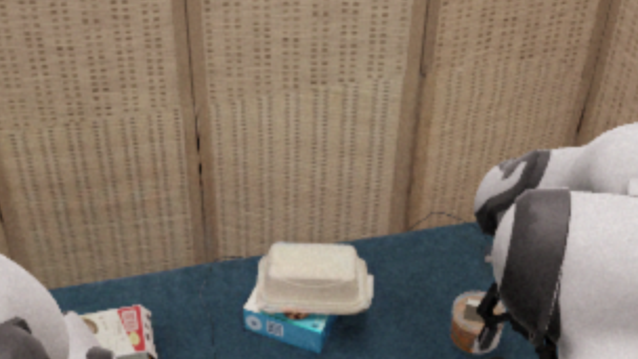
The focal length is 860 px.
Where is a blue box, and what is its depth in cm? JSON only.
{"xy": [315, 330], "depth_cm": 139.2}
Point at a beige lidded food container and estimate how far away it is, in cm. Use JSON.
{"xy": [324, 265], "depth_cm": 141.3}
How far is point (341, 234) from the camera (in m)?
2.190
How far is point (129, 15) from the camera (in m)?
1.788
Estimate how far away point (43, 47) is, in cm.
181.5
